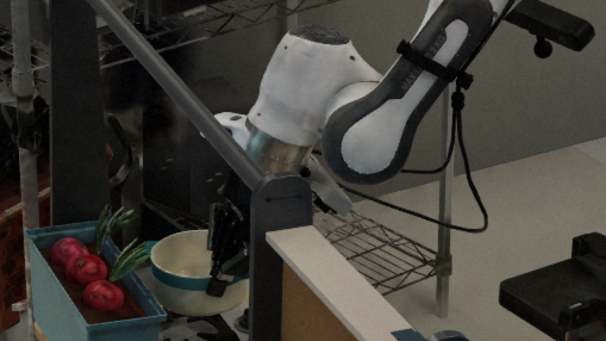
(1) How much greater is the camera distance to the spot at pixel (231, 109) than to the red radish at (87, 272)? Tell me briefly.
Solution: The spot at pixel (231, 109) is farther by 1.4 meters.
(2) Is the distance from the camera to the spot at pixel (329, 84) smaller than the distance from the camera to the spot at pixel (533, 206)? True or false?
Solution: true
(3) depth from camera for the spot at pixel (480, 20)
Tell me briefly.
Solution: Depth: 2.4 meters.
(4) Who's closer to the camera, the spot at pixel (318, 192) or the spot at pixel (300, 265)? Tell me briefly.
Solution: The spot at pixel (300, 265), it seems.
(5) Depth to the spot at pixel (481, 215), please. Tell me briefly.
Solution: Around 4.4 meters.
